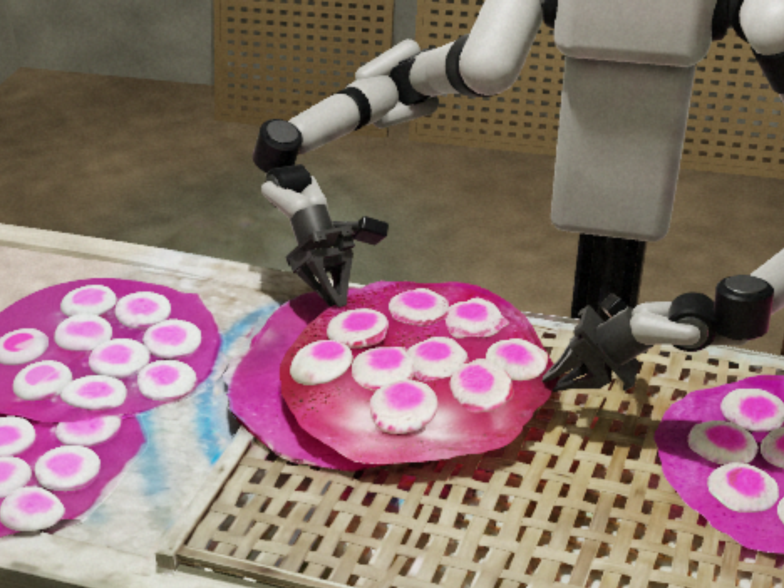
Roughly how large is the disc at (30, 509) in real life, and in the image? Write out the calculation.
Physical size ≈ 7.8 cm
Edge pixels: (0, 509), (63, 509)
Apparent size = 63 − 0 = 63 px
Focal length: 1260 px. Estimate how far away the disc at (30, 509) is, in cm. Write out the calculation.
Depth = focal length × physical size ÷ apparent size = 1260 × 7.8 ÷ 63 = 156.0 cm
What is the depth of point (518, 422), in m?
1.585
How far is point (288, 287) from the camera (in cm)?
193.5
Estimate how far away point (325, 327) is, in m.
1.734
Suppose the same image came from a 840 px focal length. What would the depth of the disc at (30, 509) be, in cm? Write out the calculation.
Depth = focal length × physical size ÷ apparent size = 840 × 7.8 ÷ 63 = 104.0 cm
